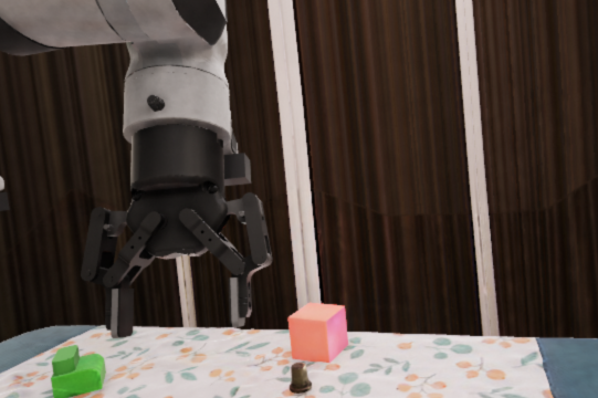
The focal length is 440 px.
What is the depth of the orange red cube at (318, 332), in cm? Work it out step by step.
Physical size ≈ 9.8 cm
Edge pixels: (318, 302), (318, 361)
Apparent size = 361 − 302 = 59 px
Distance from the camera = focal length × physical size ÷ apparent size = 440 × 9.8 ÷ 59 = 73.1 cm
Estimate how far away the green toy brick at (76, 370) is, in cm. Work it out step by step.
Physical size ≈ 7.9 cm
Edge pixels: (70, 346), (82, 393)
Apparent size = √((82 − 70)² + (393 − 346)²) = 49 px
Distance from the camera = focal length × physical size ÷ apparent size = 440 × 7.9 ÷ 49 = 70.9 cm
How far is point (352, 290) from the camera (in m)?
1.038
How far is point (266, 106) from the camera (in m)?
1.029
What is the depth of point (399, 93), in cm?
108.4
